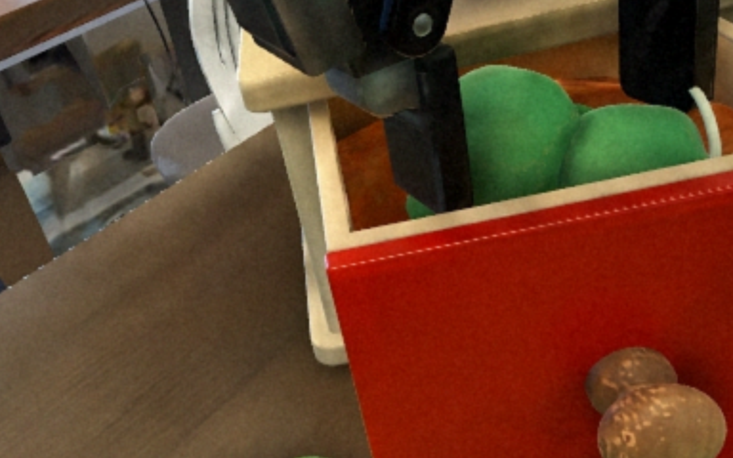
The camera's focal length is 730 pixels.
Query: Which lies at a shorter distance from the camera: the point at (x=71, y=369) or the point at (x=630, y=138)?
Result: point at (x=630, y=138)
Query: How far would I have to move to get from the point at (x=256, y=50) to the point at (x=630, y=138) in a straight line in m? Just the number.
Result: 0.109
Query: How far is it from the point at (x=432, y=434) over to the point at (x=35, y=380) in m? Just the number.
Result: 0.183
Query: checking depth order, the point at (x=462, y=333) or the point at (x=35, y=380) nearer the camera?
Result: point at (x=462, y=333)
